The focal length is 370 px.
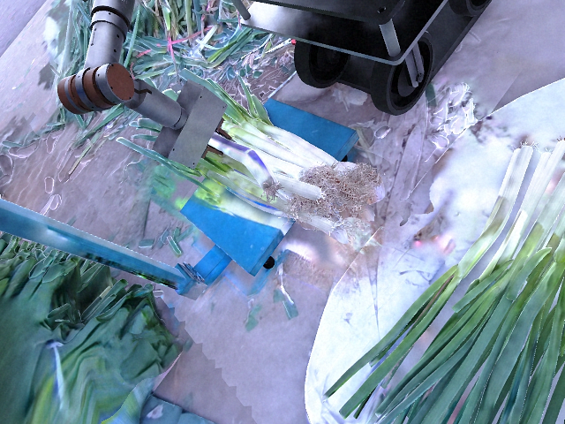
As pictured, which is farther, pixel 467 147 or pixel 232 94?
pixel 232 94

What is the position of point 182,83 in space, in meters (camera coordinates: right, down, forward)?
(-0.398, -0.511, 1.480)

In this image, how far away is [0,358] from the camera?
843 millimetres

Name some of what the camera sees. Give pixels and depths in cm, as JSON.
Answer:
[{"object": "blue platform scale", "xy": [237, 230], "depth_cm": 91.1}, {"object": "leek", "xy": [238, 152], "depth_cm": 76.9}, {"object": "long leafy vegetable", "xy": [390, 401], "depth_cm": 65.3}]

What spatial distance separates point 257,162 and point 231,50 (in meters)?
0.857

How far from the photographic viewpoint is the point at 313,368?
798 mm

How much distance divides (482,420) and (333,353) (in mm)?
301

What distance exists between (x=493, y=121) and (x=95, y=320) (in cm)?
102.3

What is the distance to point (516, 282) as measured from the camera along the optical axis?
58.9cm

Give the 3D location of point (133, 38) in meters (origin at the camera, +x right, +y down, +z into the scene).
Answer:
(-0.619, -0.722, 1.550)

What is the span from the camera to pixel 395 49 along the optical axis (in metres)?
0.633

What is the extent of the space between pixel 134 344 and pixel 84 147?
1.116 meters

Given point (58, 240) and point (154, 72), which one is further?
point (154, 72)

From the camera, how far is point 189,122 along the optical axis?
668 mm

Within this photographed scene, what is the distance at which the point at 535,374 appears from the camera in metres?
0.572

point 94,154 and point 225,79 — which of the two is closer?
point 225,79

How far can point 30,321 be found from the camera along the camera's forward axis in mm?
844

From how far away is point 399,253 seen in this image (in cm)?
80.9
